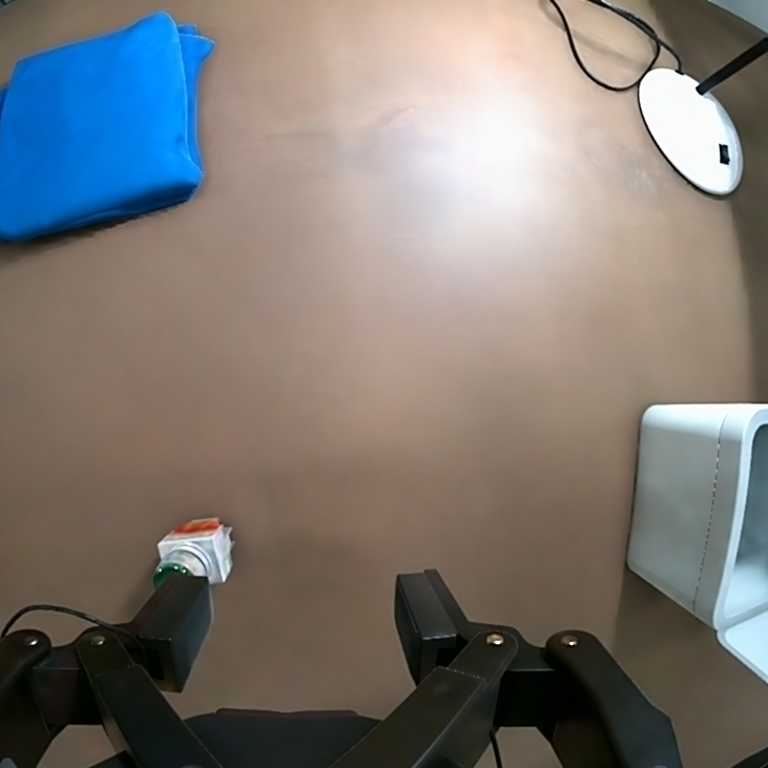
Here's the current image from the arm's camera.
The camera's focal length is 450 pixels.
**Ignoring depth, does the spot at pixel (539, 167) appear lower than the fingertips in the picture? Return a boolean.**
False

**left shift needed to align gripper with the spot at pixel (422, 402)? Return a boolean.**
False

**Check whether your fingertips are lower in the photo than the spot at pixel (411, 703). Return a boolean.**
False

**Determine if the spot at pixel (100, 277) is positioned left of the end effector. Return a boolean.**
True

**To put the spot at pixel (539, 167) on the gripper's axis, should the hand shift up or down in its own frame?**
Up

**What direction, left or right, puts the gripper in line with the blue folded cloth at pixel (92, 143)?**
Left

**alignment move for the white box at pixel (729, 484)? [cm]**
24.9cm right, 2.1cm up

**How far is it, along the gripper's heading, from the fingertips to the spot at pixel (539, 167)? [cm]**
About 12.9cm

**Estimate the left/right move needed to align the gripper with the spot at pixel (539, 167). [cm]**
17.2cm right

